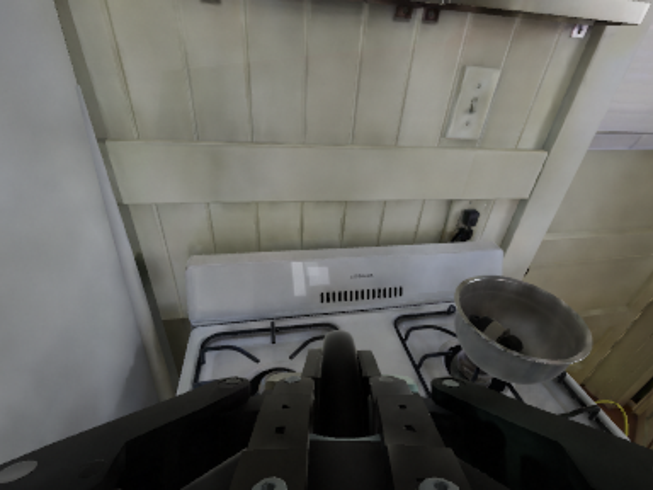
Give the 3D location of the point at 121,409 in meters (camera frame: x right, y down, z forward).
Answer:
(-0.303, 0.243, 0.482)

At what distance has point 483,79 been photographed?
1.726 feet

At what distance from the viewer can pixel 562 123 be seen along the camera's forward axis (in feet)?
1.905

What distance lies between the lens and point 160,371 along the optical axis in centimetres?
64.3

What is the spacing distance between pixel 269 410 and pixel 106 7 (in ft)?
1.755

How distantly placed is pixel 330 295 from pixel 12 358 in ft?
1.335

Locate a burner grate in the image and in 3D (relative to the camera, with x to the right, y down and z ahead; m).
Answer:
[198,370], at (-0.189, 0.185, 0.477)

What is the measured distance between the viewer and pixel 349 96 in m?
0.507

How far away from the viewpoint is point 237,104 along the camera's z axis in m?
0.486

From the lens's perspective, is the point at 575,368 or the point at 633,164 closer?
the point at 633,164

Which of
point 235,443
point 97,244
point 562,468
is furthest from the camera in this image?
point 97,244

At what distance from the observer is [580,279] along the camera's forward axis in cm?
109.4

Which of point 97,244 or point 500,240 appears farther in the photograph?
point 500,240

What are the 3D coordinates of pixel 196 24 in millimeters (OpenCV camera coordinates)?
(-171, -291, 425)

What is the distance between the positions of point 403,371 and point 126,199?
518 mm

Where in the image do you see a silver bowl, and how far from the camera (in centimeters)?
(514,301), 52.3 centimeters

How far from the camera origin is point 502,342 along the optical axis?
0.474 meters

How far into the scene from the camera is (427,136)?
1.867ft

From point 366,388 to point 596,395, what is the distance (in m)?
1.994
